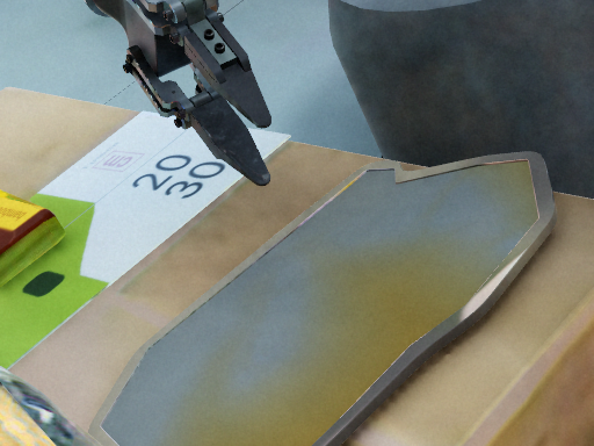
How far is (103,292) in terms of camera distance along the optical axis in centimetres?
60.1

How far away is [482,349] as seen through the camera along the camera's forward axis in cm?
43.8

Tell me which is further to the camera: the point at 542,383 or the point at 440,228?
the point at 440,228

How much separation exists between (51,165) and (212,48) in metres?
0.277

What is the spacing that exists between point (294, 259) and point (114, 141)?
270 mm

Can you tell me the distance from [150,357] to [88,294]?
3.93 inches

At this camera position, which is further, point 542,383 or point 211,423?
point 211,423

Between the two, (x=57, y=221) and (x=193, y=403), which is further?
(x=57, y=221)

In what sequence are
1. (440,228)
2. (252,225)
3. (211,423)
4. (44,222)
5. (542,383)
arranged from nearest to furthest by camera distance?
(542,383) < (211,423) < (440,228) < (252,225) < (44,222)

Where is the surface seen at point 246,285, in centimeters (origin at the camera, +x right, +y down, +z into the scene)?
(-2.4, 3.0, 53.1)

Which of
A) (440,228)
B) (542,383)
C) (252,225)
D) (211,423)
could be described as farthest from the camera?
(252,225)

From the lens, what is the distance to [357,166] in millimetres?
596

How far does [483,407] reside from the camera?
1.351 feet

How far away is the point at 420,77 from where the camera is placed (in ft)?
2.278

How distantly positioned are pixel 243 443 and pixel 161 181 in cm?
27.0

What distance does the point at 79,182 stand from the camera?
0.728 metres

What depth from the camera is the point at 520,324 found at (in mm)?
440

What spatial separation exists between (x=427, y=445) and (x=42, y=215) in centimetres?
33.7

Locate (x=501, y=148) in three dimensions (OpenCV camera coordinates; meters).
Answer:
(0.129, -0.047, 0.699)

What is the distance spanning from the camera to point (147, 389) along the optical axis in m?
0.496

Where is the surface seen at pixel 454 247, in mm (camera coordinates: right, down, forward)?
(69, 11, 486)

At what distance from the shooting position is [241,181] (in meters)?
0.638

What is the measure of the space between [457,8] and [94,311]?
27.9 centimetres
